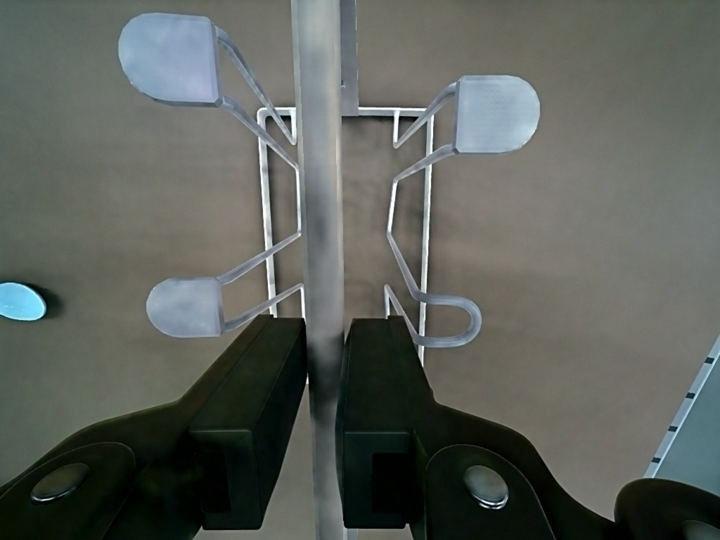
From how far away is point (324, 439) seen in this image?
83 millimetres

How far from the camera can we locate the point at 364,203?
0.241 meters

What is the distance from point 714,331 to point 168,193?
0.505 meters

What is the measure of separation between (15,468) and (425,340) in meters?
0.465

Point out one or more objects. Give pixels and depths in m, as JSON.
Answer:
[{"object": "blue spoon", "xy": [22, 297], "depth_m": 0.255}, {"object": "white cup rack", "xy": [174, 73], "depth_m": 0.075}]

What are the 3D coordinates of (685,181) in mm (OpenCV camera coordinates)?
(269, -74, 238)

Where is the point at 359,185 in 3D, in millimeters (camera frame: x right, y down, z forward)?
(0, -70, 238)

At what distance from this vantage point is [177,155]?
23.2 cm

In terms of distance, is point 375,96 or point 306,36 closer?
point 306,36

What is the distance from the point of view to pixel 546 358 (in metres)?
0.273

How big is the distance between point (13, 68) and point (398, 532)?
21.64 inches

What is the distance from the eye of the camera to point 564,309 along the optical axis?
0.860ft

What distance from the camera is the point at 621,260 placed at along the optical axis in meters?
0.252

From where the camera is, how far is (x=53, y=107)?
22.4cm

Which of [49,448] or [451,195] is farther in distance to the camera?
[49,448]

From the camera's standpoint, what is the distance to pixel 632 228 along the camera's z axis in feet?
0.808

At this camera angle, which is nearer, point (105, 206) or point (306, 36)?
point (306, 36)

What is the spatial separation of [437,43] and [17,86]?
32.3 centimetres
